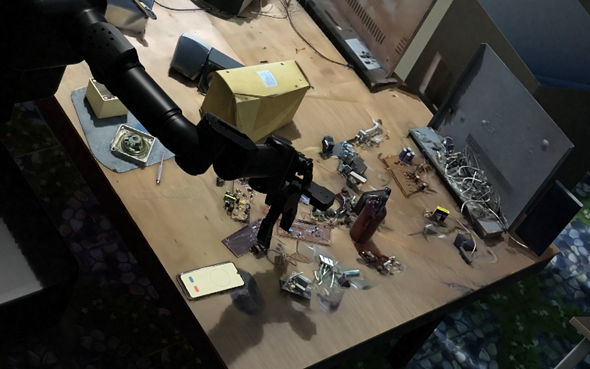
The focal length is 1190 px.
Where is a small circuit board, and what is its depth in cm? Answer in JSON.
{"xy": [242, 213], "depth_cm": 311.9}
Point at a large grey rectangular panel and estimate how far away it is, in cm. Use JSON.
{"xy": [514, 135], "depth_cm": 335.9}
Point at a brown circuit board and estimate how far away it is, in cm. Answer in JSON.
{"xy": [306, 231], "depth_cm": 316.1}
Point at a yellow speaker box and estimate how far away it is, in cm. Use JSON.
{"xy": [273, 100], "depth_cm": 323.8}
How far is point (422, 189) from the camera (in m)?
3.415
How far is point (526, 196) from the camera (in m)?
3.353
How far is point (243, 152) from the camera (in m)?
2.587
